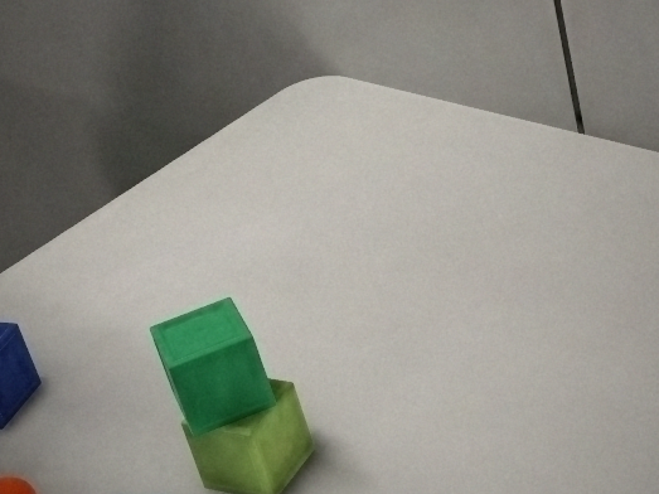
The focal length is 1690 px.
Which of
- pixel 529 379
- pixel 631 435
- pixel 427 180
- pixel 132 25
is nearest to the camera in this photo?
pixel 631 435

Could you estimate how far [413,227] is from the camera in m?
1.29

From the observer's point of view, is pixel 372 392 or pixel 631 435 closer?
pixel 631 435

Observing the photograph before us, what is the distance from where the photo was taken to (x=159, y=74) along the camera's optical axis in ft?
5.87

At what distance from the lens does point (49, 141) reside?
205.9 cm

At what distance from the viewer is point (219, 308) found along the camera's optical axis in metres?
1.05

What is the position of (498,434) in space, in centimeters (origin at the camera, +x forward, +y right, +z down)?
(105.8, 10.5, 11.7)

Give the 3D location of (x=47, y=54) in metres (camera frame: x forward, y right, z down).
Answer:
(1.945, -0.324, -0.221)

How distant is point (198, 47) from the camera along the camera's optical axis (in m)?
1.70

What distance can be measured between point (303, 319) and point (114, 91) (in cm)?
72.8

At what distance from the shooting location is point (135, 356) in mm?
1231

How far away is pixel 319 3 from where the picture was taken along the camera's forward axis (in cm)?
151.9

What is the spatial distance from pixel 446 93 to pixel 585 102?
15.7 centimetres

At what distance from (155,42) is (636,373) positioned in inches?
32.73

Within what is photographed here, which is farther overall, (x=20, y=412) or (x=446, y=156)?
(x=446, y=156)

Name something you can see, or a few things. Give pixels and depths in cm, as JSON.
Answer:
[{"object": "green cube", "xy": [198, 345], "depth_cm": 102.2}, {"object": "light green block", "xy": [262, 470], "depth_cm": 103.9}]

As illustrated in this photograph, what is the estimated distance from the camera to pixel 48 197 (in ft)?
7.04

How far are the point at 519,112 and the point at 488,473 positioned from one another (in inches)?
17.77
